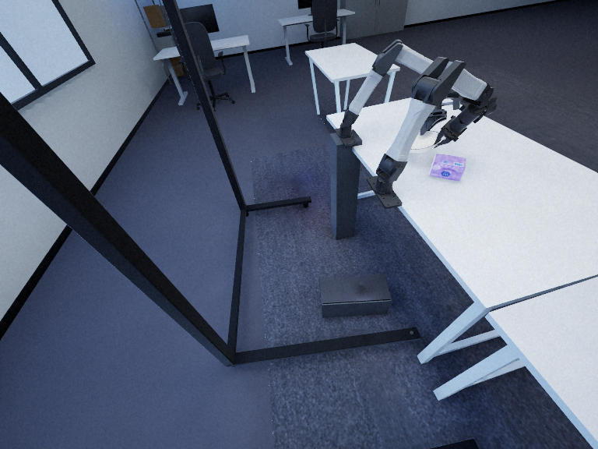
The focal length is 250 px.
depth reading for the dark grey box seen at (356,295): 4.5 feet
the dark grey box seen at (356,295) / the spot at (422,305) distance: 1.4 feet
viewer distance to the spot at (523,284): 2.3 feet
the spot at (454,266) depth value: 2.5 feet
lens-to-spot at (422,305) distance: 4.8 feet
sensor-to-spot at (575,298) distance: 2.1 feet
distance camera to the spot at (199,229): 6.9 feet
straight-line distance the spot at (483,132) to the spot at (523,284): 3.1 feet
